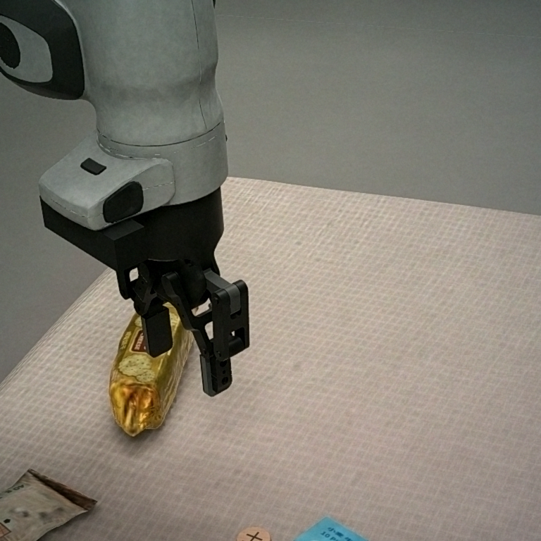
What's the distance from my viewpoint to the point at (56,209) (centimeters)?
90.9cm.
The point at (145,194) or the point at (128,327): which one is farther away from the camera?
The point at (128,327).
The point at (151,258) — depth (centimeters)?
94.9cm.
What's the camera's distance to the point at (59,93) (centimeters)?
91.3cm.
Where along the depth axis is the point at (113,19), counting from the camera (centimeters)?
85.3cm.
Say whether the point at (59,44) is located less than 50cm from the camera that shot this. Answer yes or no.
No.
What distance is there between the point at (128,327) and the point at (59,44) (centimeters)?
37.7cm.
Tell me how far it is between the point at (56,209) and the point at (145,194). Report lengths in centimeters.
6.2cm.
